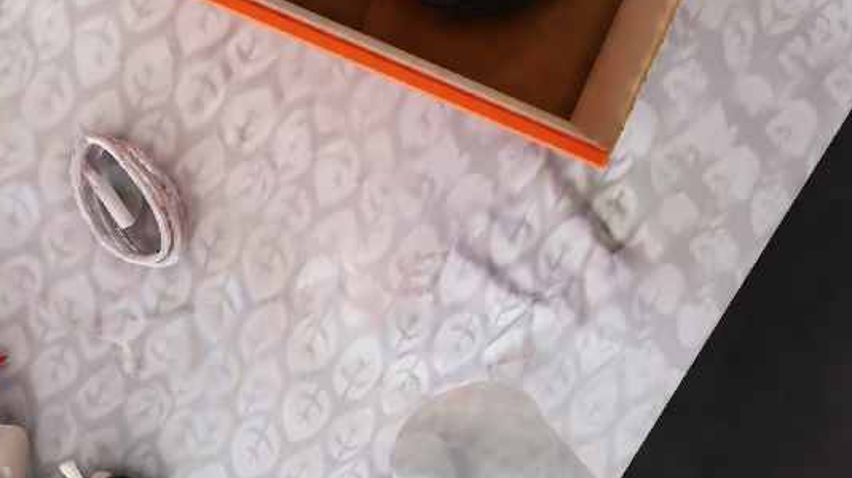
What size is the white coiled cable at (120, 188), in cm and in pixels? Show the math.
Real size ≈ 6.0 cm
Opposite edges: (88, 133), (166, 266)
Size in pixels = √((166 − 88)² + (266 − 133)²) = 154 px
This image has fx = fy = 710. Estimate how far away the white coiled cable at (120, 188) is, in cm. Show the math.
Distance from the camera = focal length × real size ÷ size in pixels = 710 × 6.0 ÷ 154 = 27.7 cm
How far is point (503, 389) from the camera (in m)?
0.125
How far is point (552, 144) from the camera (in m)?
0.186
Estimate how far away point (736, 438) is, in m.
0.429
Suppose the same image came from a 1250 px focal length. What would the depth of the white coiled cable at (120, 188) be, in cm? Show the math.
Distance from the camera = focal length × real size ÷ size in pixels = 1250 × 6.0 ÷ 154 = 48.7 cm
